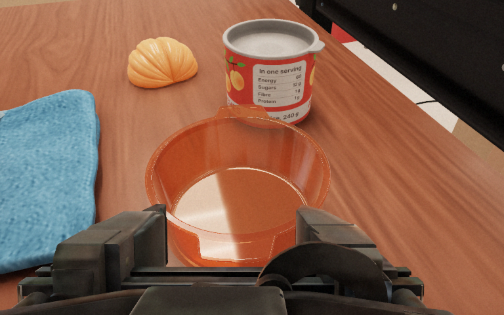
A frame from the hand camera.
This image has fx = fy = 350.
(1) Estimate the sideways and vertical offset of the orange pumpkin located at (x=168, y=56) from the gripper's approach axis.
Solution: Left by 6.2 cm and up by 10.0 cm.
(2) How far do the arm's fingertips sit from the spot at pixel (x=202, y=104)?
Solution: 16.5 cm.
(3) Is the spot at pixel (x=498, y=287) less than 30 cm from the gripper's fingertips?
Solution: Yes.
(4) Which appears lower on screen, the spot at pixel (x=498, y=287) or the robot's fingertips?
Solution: The spot at pixel (x=498, y=287).
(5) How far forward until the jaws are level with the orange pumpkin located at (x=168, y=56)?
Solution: 17.0 cm.
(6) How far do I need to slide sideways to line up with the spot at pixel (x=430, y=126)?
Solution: Right by 13.6 cm.
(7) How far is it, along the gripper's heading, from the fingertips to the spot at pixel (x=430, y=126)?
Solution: 12.5 cm.
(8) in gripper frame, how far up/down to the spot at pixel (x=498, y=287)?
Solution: Down by 3.0 cm.
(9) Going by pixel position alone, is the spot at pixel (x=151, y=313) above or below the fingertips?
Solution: Below.
